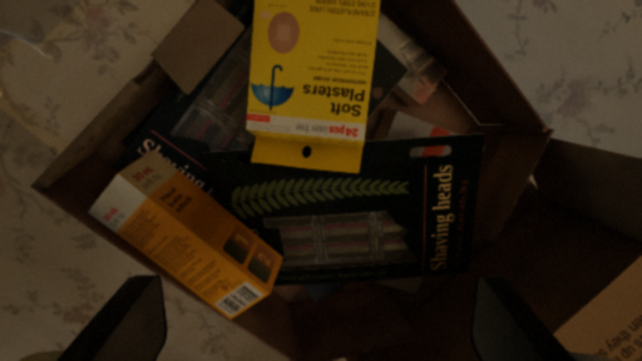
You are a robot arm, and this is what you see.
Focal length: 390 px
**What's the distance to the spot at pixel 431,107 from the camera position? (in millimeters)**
383

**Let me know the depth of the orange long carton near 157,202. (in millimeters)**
261

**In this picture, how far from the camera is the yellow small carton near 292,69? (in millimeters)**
251

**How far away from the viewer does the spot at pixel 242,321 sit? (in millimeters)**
320

